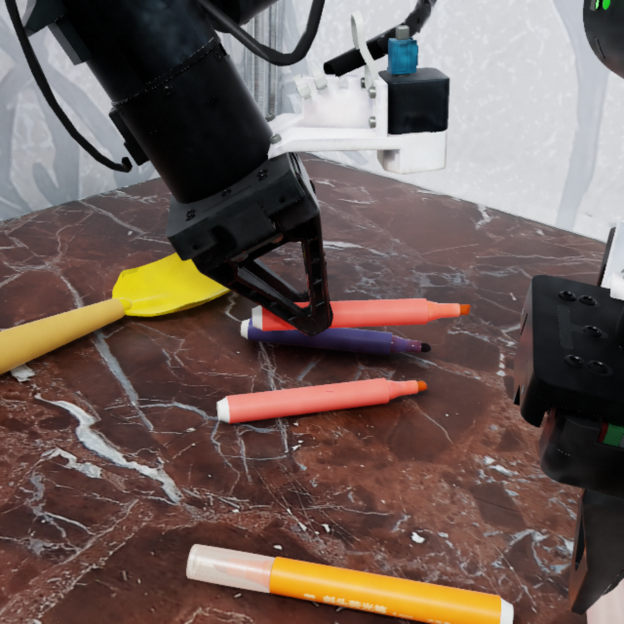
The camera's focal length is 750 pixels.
Comparing the yellow toy shovel seen at (162,297) with the red pen seen at (358,308), the nearer to the camera is the red pen.
In this image, the depth of the orange pen seen at (427,598) is roughly 12 in.
In camera coordinates, pixel (570,504) has a depth of 15 in.
